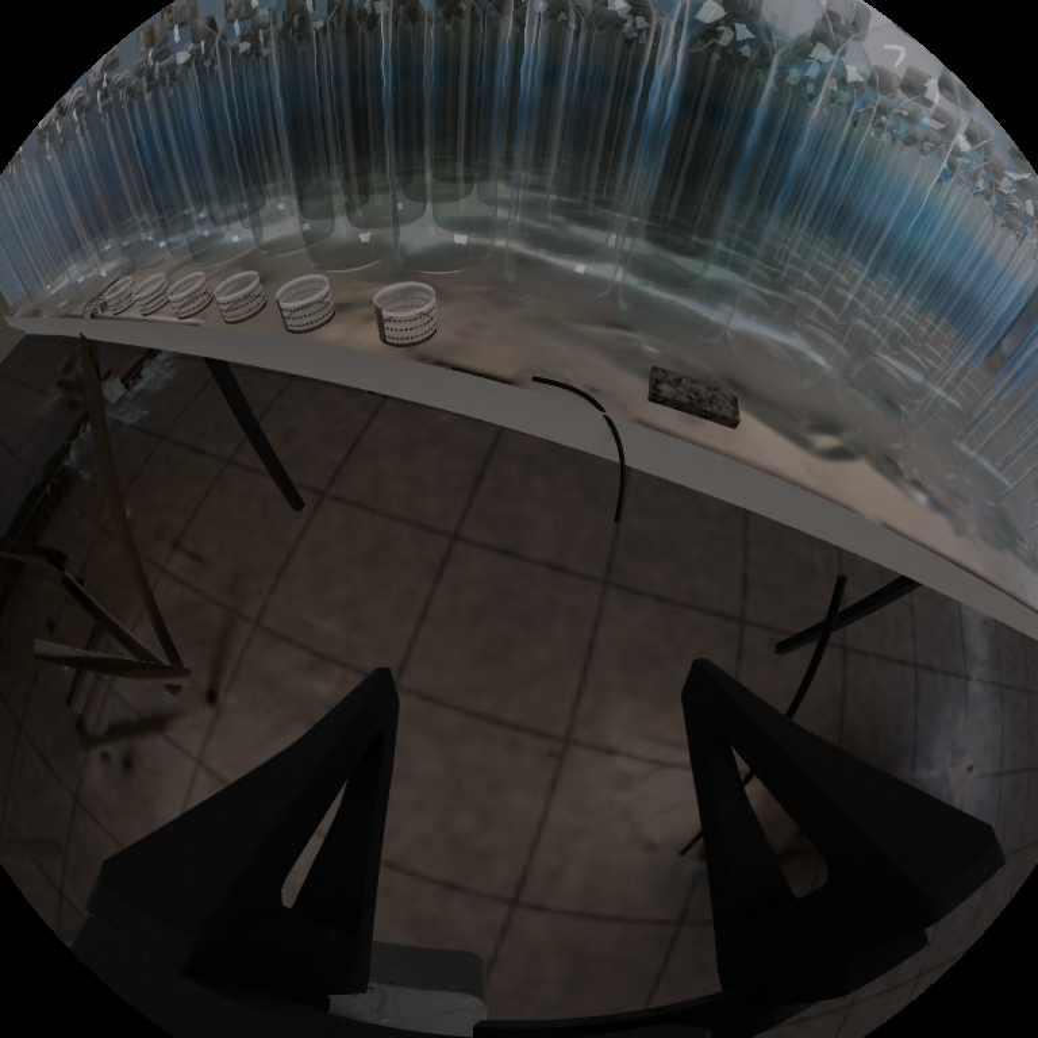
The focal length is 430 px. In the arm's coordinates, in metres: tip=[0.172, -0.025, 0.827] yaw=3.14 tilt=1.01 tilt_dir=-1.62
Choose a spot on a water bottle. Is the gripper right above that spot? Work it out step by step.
Water bottle: at (908, 369)
Going straight down, the gripper lands at: (489, 736)
Gap right in the picture ≈ 0.211 m
Gap up in the picture ≈ 0.137 m
Picture right, in the arm's axes = (cos(yaw), sin(yaw)) = (cos(3.14), sin(3.14)) = (-1.000, 0.002)
Picture up, in the arm's axes = (-sin(yaw), cos(yaw)) = (-0.002, -1.000)
Move = gap right · picture right + gap up · picture up = 0.211 · (-1.000, 0.002) + 0.137 · (-0.002, -1.000) = (-0.211, -0.137) m
Goal = tip + move = (0.172, -0.025) + (-0.211, -0.137) = (-0.039, -0.162) m
Distance to move = √((-0.211)² + (-0.137)²) = 0.252 m
Lined up (within 0.02 m)? 0.252 ≥ 0.02, so no
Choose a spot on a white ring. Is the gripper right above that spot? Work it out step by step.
White ring: at (188, 292)
Going straight down, the gripper lands at: (489, 736)
Gap right in the picture ≈ -0.231 m
Gap up in the picture ≈ 0.224 m
Picture right, in the arm's axes = (cos(yaw), sin(yaw)) = (cos(3.14), sin(3.14)) = (-1.000, 0.002)
Picture up, in the arm's axes = (-sin(yaw), cos(yaw)) = (-0.002, -1.000)
Move = gap right · picture right + gap up · picture up = -0.231 · (-1.000, 0.002) + 0.224 · (-0.002, -1.000) = (0.231, -0.224) m
Goal = tip + move = (0.172, -0.025) + (0.231, -0.224) = (0.403, -0.249) m
Distance to move = √(0.231² + (-0.224)²) = 0.322 m
Lined up (within 0.02 m)? 0.322 ≥ 0.02, so no
